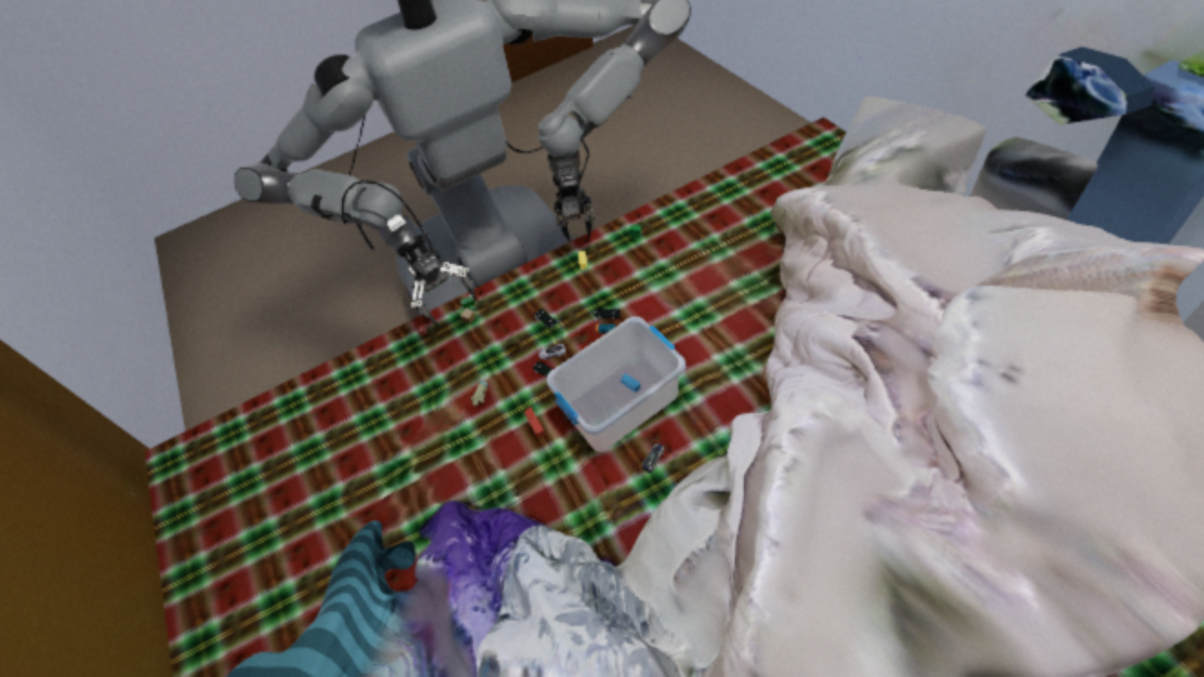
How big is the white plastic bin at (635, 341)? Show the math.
Actual size ≈ 27.0 cm
Edges: (568, 418), (670, 342)
Size in the image = √((670 − 568)² + (418 − 342)²) = 127 px
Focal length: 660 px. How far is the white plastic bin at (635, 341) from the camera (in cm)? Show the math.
Depth = focal length × actual size ÷ size in the image = 660 × 27.0 ÷ 127 = 140.3 cm
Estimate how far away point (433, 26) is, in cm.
139.7
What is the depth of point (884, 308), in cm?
123.2
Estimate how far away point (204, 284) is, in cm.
278.4
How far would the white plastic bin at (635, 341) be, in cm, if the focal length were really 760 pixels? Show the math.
Depth = focal length × actual size ÷ size in the image = 760 × 27.0 ÷ 127 = 161.6 cm
